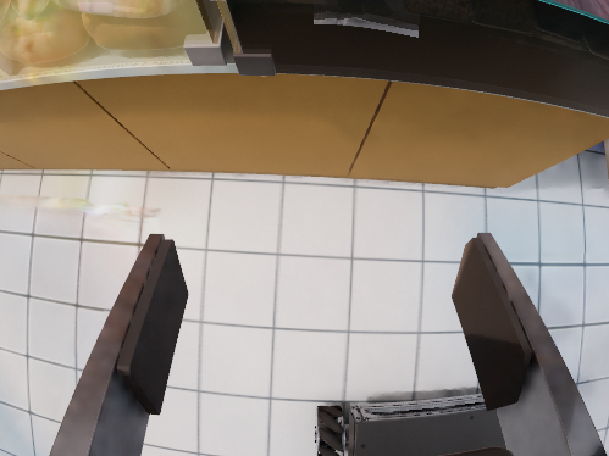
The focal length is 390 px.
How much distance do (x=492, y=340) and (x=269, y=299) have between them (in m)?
1.009

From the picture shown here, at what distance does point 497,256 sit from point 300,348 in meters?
1.016

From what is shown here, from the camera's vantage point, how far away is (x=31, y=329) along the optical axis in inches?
40.92

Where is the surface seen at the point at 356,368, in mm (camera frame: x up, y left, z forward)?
(-399, -149, 1047)

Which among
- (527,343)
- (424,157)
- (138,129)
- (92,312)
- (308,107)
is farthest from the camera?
(92,312)

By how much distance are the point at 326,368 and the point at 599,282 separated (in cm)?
99.5

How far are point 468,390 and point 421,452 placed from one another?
356 mm

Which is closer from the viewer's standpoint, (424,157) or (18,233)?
(424,157)

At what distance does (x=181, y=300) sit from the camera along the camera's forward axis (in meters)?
0.106

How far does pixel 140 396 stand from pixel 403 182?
1107 mm

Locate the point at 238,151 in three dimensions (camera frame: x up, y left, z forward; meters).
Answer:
(0.172, 0.149, 0.857)

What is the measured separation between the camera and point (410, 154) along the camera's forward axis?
81.3cm

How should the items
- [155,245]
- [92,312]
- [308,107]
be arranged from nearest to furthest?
[155,245] → [308,107] → [92,312]

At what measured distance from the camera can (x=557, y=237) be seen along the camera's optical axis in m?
1.104

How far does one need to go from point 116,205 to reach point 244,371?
62.7 cm

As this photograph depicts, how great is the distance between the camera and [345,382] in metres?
1.041

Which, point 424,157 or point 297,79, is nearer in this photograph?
point 297,79

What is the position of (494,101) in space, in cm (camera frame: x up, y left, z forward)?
(19.3, -29.5, 53.1)

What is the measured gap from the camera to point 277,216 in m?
1.100

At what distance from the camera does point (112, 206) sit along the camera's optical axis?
109.7 cm

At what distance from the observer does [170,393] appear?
102.8cm

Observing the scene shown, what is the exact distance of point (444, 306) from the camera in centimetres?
107.2

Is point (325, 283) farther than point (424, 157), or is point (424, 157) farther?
point (325, 283)
